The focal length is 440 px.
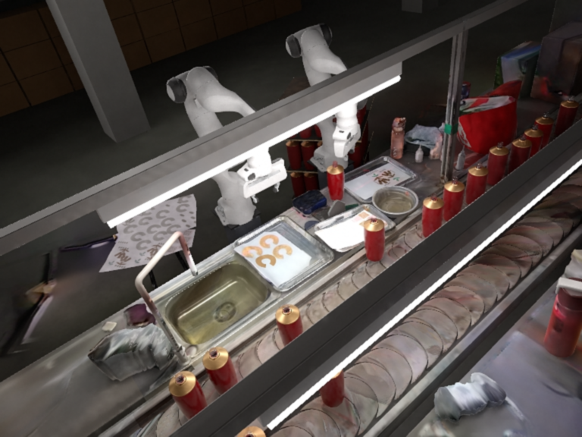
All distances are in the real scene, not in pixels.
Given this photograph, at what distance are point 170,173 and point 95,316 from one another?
197.9 centimetres

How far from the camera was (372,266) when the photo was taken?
1726 mm

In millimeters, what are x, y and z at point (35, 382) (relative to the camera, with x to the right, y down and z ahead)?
(-895, 576, 1531)

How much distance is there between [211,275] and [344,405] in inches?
31.45

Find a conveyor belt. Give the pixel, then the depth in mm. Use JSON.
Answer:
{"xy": [360, 392], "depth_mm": 1328}

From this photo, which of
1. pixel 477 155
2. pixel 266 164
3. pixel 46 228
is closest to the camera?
pixel 46 228

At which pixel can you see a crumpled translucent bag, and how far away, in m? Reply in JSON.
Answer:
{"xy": [117, 362], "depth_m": 1.446}

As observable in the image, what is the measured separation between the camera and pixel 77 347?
1.627 metres

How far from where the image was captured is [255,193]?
1.645m

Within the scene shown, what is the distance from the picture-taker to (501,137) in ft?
7.458

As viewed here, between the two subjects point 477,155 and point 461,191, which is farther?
point 477,155

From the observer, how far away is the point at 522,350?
1385 millimetres

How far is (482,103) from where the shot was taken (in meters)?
2.356

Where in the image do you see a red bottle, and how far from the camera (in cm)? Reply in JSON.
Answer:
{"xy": [185, 395], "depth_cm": 121.7}

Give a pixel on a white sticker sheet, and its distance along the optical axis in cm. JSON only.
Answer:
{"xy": [253, 249], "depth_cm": 191.3}

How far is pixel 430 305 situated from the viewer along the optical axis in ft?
5.061

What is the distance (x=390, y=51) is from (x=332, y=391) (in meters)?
1.117

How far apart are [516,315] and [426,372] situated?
0.427m

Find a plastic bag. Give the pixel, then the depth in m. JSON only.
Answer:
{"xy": [421, 134], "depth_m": 2.362}

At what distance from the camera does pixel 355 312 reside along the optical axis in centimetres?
66.1

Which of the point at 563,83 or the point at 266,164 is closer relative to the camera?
the point at 266,164

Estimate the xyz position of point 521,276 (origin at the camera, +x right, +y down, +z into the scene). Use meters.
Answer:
(0.840, 0.211, 1.588)
